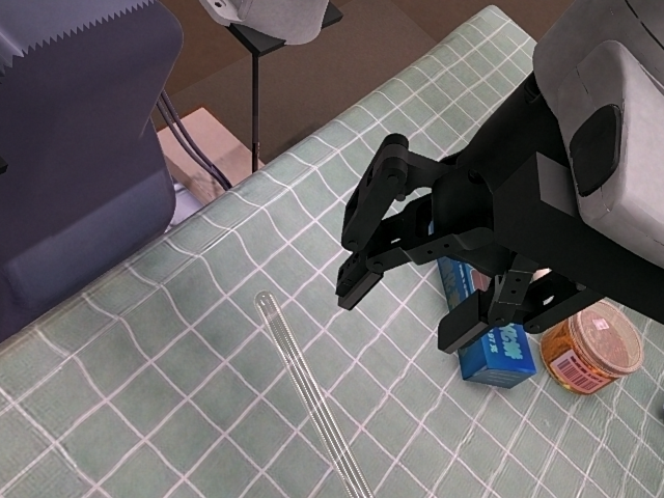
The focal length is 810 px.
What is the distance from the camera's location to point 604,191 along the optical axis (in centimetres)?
26.5

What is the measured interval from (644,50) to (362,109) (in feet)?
2.117

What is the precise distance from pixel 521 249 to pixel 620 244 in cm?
3.4

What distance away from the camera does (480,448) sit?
0.710 meters

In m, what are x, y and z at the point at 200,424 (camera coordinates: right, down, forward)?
(-0.097, 0.129, 0.594)

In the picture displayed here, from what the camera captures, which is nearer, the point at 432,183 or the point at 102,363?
the point at 432,183

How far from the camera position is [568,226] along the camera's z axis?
0.279m

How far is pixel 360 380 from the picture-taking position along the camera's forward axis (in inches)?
27.11

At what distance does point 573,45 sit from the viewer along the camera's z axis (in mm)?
301

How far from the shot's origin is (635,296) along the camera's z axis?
301 mm

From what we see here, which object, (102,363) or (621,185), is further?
(102,363)

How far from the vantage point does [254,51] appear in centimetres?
87.3

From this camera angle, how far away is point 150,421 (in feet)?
1.895

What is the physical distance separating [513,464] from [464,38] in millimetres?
627

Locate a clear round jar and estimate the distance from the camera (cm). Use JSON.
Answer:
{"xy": [574, 375], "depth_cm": 79.0}

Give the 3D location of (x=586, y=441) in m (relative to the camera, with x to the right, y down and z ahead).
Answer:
(0.245, 0.185, 0.782)

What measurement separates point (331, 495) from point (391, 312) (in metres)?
0.198

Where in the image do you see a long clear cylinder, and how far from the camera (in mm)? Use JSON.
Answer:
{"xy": [315, 394], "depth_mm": 635}

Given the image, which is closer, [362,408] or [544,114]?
[544,114]
